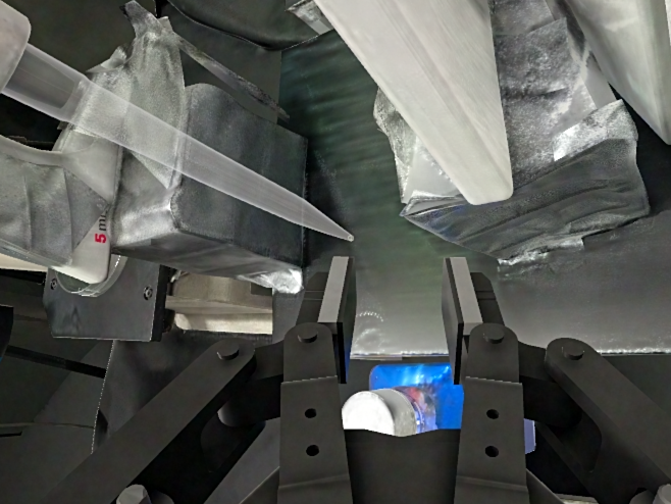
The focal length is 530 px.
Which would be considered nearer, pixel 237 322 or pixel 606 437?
pixel 606 437

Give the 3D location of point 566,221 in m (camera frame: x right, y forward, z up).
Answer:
(0.115, 0.249, 0.015)

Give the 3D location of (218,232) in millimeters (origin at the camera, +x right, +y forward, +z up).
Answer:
(-69, 329, 12)

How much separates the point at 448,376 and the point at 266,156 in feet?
0.636

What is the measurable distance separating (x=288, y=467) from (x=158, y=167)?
0.869 ft

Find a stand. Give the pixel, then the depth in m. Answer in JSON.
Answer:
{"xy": [471, 165], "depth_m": 0.176}

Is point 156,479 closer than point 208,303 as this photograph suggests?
Yes

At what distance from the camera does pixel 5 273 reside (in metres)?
1.067

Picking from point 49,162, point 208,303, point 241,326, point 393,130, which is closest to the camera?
point 393,130

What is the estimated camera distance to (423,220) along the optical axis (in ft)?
0.715

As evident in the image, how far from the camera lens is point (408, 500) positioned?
0.094 meters

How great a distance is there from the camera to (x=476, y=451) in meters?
0.094

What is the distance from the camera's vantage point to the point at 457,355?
0.465 ft

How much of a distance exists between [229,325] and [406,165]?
46.9 centimetres

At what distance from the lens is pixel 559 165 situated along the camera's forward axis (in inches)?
7.27

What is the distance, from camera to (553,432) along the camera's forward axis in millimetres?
126

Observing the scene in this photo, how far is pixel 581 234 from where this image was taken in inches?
10.69

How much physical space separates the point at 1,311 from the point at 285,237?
0.318 metres
